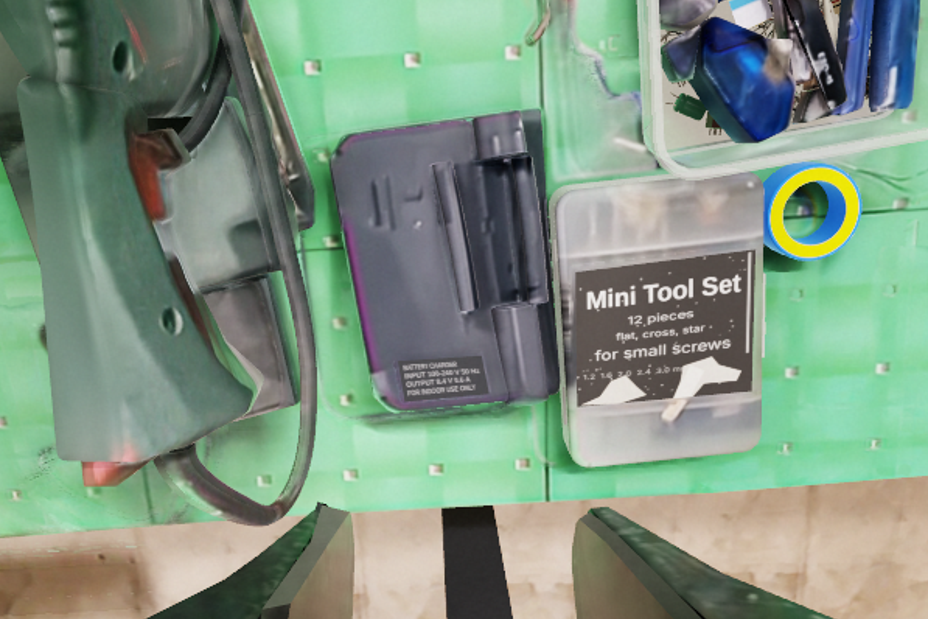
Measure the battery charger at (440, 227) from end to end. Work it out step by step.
True span ≈ 12.2 cm
Edges: (433, 120), (454, 407)
Span in pixels = √((454 - 433)² + (407 - 120)²) = 288 px
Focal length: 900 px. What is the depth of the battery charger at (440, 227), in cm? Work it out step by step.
Distance = focal length × true span / span in pixels = 900 × 12.2 / 288 = 38.1 cm
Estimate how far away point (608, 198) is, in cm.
37.7
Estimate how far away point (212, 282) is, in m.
0.355
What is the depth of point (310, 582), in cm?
8.7
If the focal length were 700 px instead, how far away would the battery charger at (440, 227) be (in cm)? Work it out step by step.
Distance = focal length × true span / span in pixels = 700 × 12.2 / 288 = 29.7 cm
